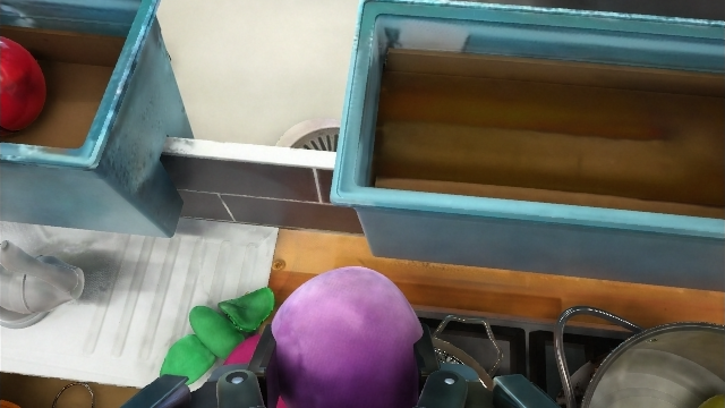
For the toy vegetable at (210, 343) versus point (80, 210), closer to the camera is point (80, 210).
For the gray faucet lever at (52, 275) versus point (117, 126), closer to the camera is point (117, 126).
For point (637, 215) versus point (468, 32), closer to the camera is point (637, 215).
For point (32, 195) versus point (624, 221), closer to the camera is point (624, 221).
